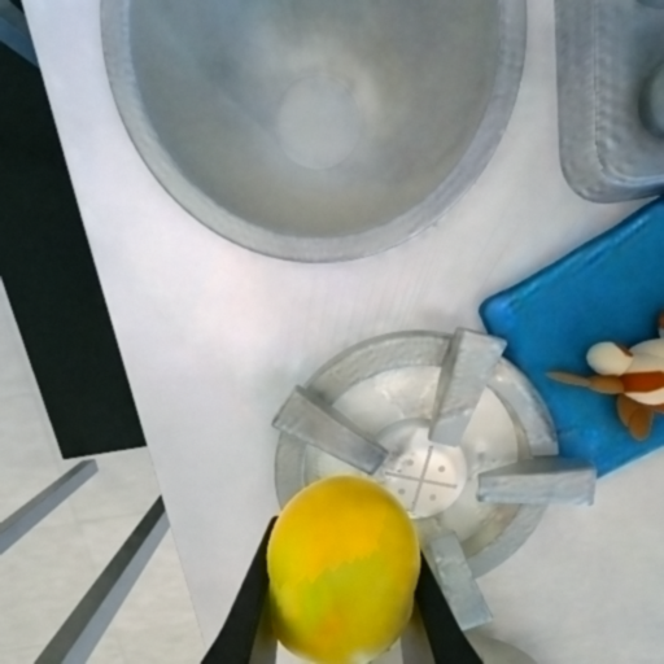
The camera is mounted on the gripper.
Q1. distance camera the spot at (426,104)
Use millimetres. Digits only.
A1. 162

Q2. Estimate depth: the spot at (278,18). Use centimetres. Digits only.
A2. 16.2

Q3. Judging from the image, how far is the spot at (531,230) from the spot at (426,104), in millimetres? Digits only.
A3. 85

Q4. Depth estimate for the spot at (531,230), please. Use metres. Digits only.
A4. 0.138

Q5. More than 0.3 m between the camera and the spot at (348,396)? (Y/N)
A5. N

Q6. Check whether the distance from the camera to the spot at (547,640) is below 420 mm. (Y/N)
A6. Y

